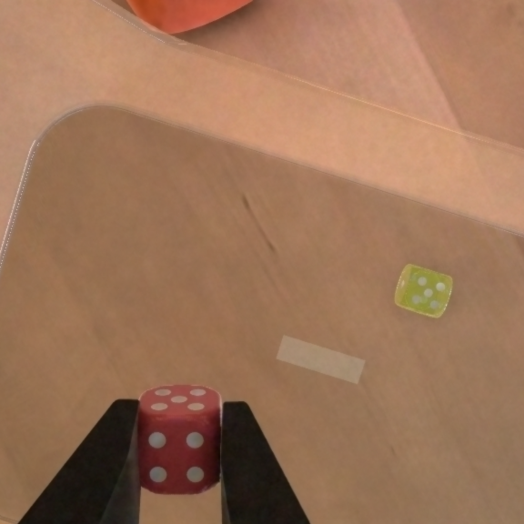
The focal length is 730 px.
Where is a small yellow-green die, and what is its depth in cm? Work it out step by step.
Location: (435, 287)
Endpoints: (397, 283), (448, 299)
Size in the image = √((448 − 397)² + (299 − 283)²) = 53 px
True size ≈ 1.8 cm
Distance = focal length × true size ÷ size in the image = 730 × 1.8 ÷ 53 = 24.8 cm
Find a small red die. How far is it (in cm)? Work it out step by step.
Location: (182, 458)
Endpoints: (179, 385), (179, 494)
Size in the image = 494 − 385 = 109 px
True size ≈ 1.8 cm
Distance = focal length × true size ÷ size in the image = 730 × 1.8 ÷ 109 = 12.1 cm
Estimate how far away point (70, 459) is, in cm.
10.3
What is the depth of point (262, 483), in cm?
9.9
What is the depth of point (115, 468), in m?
0.101
